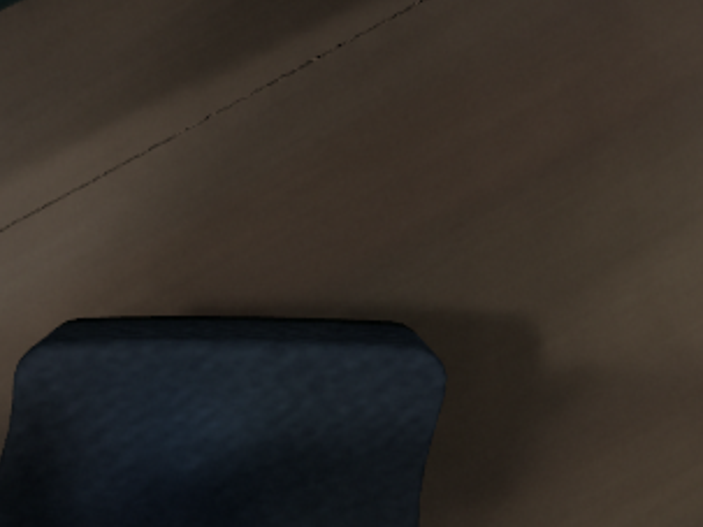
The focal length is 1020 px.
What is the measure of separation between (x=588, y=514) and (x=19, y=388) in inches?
5.44

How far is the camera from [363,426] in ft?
0.54

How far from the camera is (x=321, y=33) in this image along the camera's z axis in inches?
8.76

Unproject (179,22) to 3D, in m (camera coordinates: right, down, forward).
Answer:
(-0.037, -0.053, 0.220)

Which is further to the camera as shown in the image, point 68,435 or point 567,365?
point 567,365

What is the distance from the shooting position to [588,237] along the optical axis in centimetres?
23.2

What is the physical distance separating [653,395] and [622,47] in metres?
0.08

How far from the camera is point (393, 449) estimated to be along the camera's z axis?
0.16m

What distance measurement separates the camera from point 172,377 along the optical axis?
6.28 inches

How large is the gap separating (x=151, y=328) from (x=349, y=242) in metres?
0.07

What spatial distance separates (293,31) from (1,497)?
117 millimetres

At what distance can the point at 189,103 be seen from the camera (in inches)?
8.72

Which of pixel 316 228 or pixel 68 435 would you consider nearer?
pixel 68 435

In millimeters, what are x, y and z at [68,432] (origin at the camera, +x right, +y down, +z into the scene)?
(-45, 27, 159)

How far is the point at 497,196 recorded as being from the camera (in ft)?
0.75

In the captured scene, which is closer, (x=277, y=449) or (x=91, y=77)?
(x=277, y=449)

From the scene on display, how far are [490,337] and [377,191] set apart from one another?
0.04m

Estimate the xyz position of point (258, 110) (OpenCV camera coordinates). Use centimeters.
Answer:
(-2.0, -3.4, 22.3)

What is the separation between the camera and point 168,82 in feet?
0.72

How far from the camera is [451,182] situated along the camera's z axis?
0.23 m

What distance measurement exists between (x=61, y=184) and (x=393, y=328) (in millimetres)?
87
